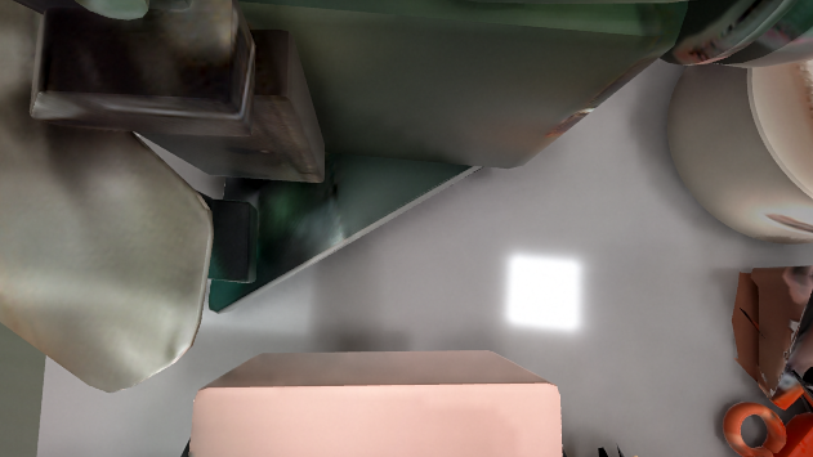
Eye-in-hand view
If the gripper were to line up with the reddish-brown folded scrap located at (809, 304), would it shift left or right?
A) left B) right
B
